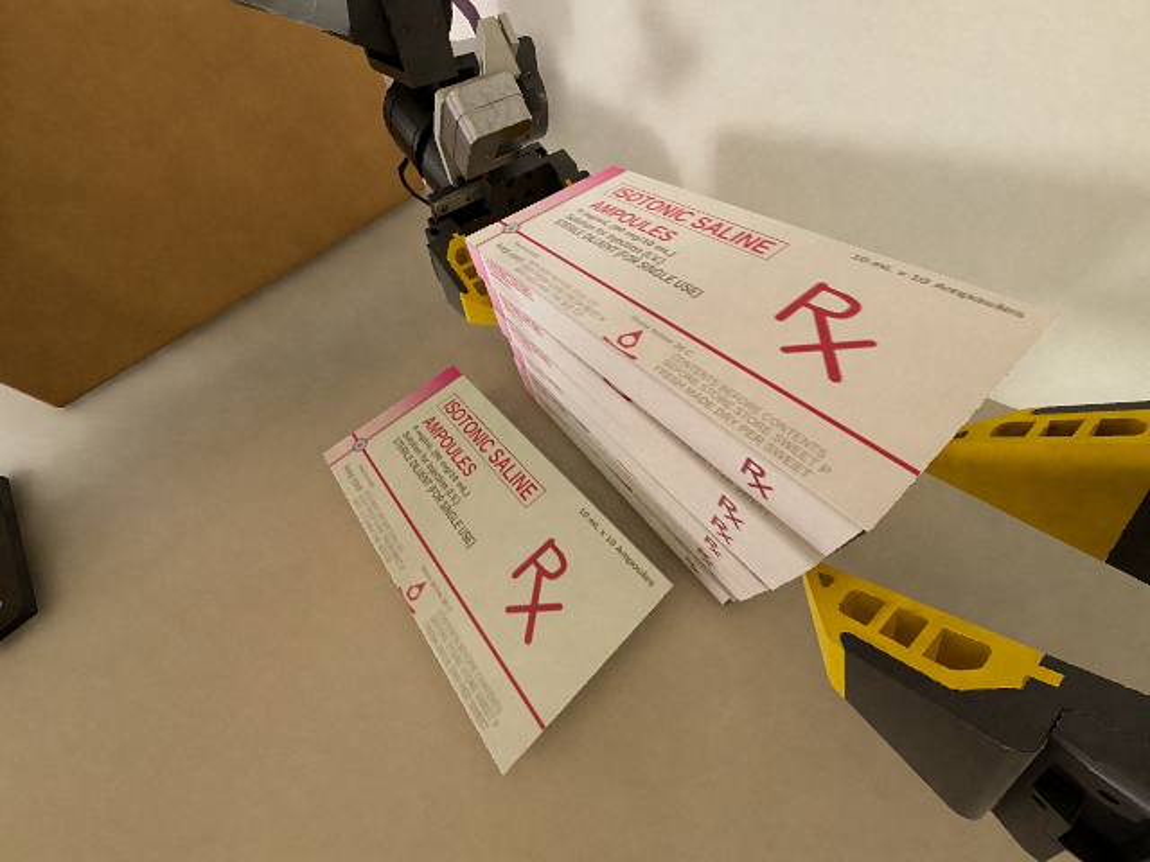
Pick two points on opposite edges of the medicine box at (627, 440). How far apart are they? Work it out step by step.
Actual size ≈ 22.1 cm
Endpoints: (494, 314), (779, 585)
Apparent size = √((779 − 494)² + (585 − 314)²) = 393 px
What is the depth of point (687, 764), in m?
0.183
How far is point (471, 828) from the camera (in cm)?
18.0
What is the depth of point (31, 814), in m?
0.202
